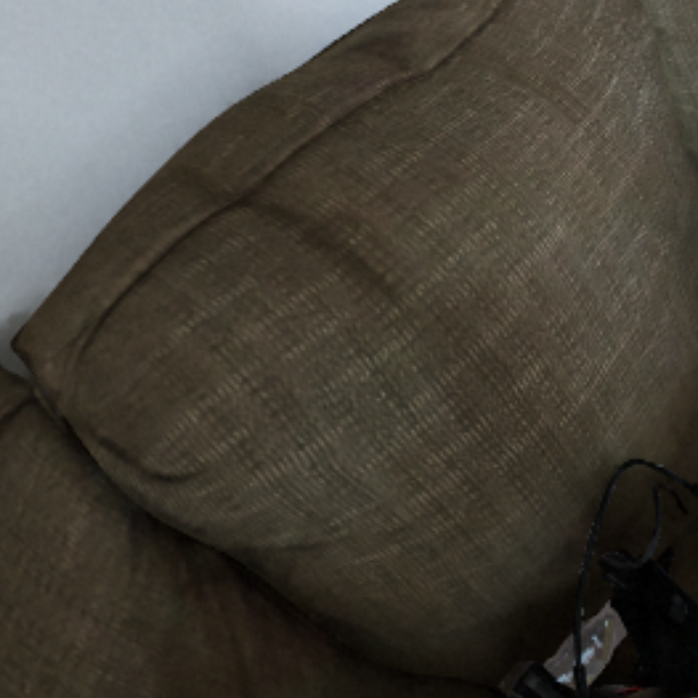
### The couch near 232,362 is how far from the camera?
0.286 m

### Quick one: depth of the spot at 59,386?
0.299 m

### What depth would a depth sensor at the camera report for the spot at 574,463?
0.354 m

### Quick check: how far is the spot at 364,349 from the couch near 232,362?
0.064 m

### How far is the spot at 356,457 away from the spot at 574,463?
0.139 m

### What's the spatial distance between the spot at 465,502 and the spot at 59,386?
0.227 m

